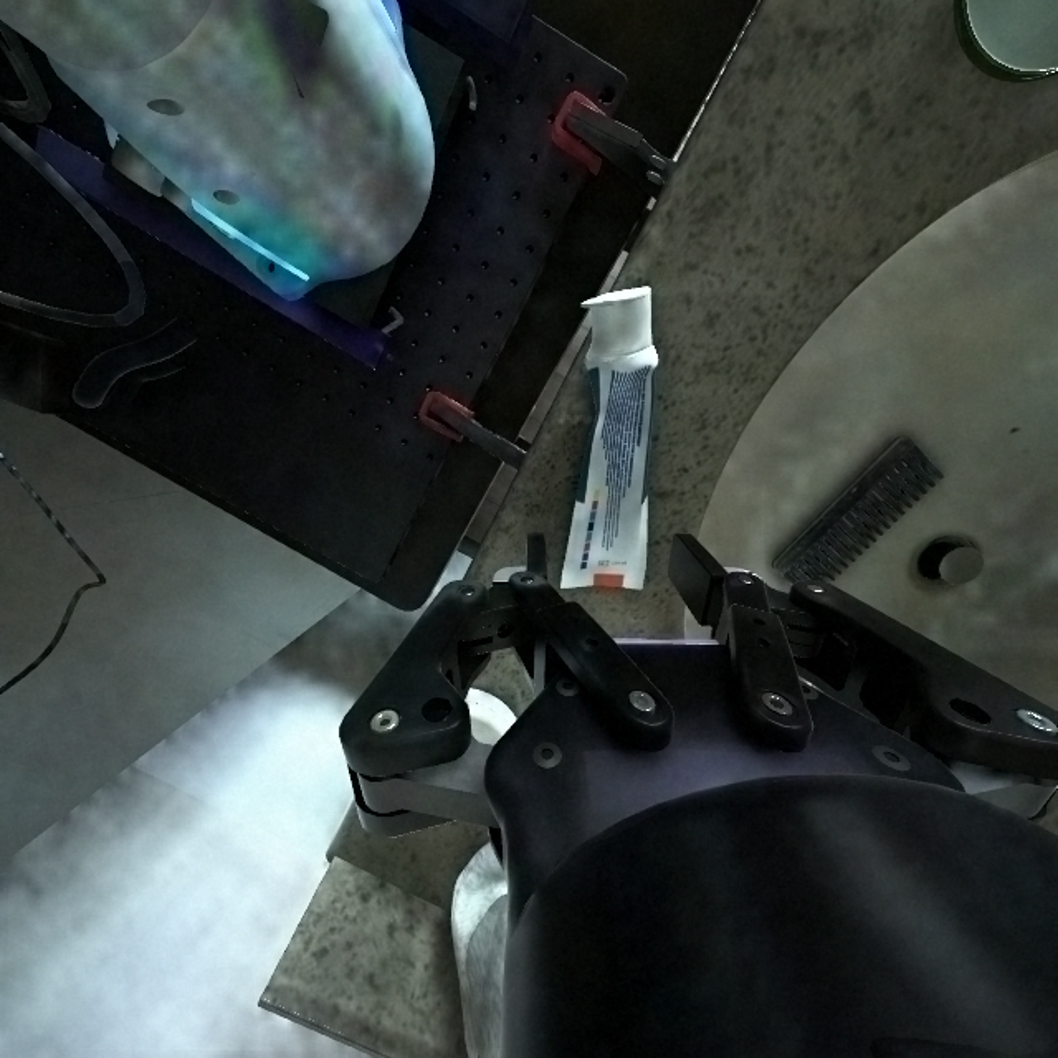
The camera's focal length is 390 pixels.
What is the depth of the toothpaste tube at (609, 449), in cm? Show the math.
Physical span ≈ 12.7 cm
Opposite edges: (602, 585), (615, 360)
Apparent span = √((615 − 602)² + (585 − 360)²) = 225 px
Distance from the camera = focal length × physical span / apparent span = 390 × 12.7 / 225 = 22.0 cm
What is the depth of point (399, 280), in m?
0.300
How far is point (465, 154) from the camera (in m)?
0.276
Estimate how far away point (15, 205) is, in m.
0.311
